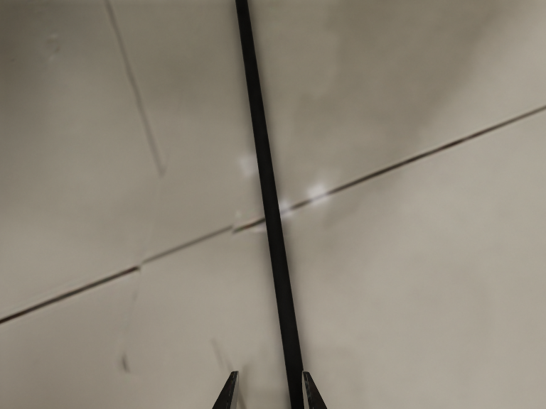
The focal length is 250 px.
Prompt: Teleop check — nudging the hand 8 cm forward, would it still be short of pixel (162,94)? Yes or no?
Response: Yes.

Prompt: In the tool frame, what's the up-or-down component of the offset to pixel (162,94) from the tool axis in centimeters?
Response: 13.3 cm up.

Prompt: how far is the black rod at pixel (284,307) away from the gripper tips
(in centimeters)
Response: 5.5 cm.

Prompt: If the gripper were to line up with pixel (204,8), would it shift left or right?
Response: Left.

Prompt: Is the gripper more to the left than pixel (16,172) is? Yes or no?
Response: No.

Prompt: depth from camera for pixel (16,172)
(in centimeters)
Response: 18.1 cm.

